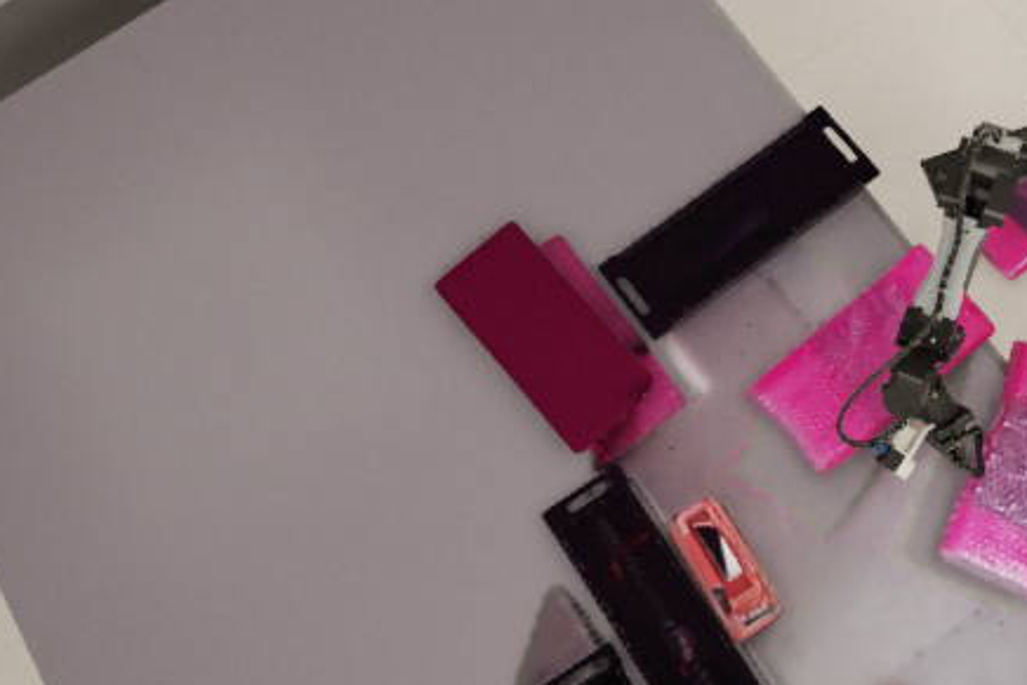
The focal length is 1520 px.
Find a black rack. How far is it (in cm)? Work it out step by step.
Pixel: (693, 248)
Opposite edges: (714, 185), (768, 260)
Span in pixels = √((768 - 714)² + (260 - 185)²) = 92 px
Real span ≈ 15.5 cm
Depth = focal length × real span / span in pixels = 1520 × 15.5 / 92 = 256.1 cm
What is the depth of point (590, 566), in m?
2.288
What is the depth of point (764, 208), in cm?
246.3
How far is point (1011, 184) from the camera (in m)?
2.045
